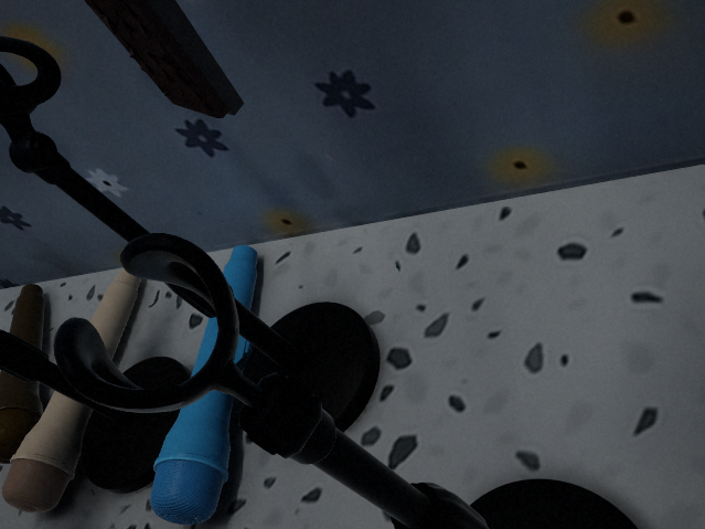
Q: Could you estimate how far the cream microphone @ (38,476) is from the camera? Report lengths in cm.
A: 48.8 cm
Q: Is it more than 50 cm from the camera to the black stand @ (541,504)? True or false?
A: false
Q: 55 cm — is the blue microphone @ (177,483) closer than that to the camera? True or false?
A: true
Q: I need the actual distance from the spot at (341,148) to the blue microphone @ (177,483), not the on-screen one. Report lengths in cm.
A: 25.6 cm
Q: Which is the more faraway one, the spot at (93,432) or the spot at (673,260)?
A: the spot at (93,432)
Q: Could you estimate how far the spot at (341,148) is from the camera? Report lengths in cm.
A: 46.1 cm
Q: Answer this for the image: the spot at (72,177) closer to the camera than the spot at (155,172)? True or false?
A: true
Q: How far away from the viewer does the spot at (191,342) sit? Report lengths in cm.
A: 54.9 cm
